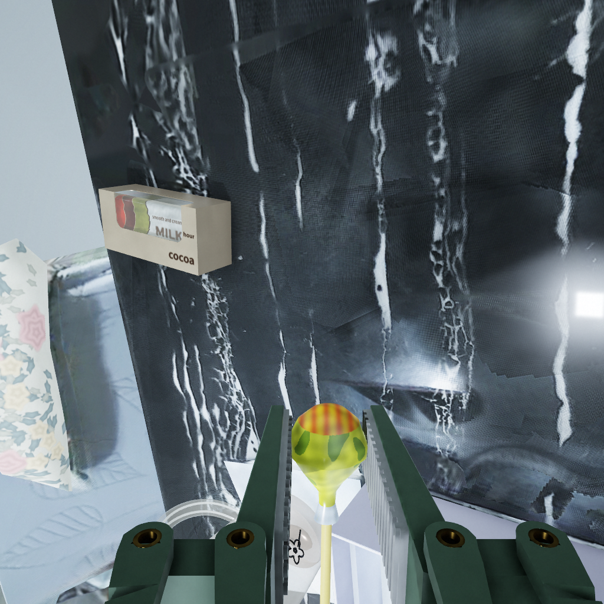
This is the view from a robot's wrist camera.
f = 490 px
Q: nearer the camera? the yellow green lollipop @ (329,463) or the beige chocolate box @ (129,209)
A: the yellow green lollipop
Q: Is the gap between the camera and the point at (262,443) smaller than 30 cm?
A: yep
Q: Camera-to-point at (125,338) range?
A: 62.3 cm
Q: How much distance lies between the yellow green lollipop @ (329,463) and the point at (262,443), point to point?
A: 2.4 cm
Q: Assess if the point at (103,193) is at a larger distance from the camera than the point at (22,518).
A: nope
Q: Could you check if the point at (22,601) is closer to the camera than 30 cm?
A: nope
